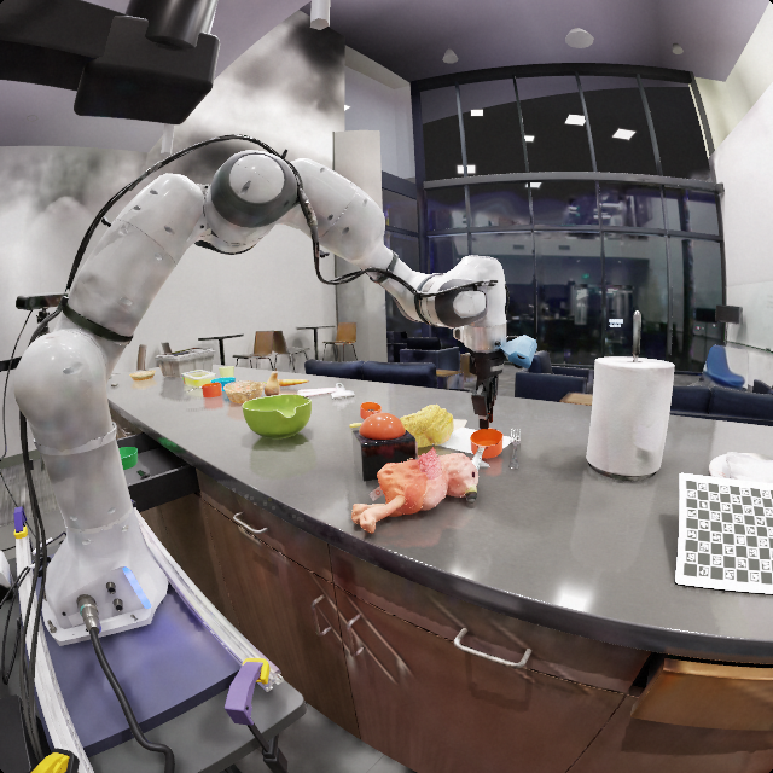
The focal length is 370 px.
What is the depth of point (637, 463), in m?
0.581
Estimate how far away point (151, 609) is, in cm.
38.2
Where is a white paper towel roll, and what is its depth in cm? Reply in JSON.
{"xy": [633, 399], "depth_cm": 57.0}
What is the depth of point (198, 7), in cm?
7.2
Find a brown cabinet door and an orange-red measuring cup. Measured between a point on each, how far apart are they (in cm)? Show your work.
Brown cabinet door: at (272, 594), depth ≈ 77.3 cm
Orange-red measuring cup: at (484, 448), depth ≈ 75.0 cm
Gap in the image plane ≈ 60.2 cm
Depth gap = 77.3 - 75.0 = 2.3 cm
Distance = √(gap in the image plane² + depth gap²) = √(60.2² + 2.3²) = 60.2 cm
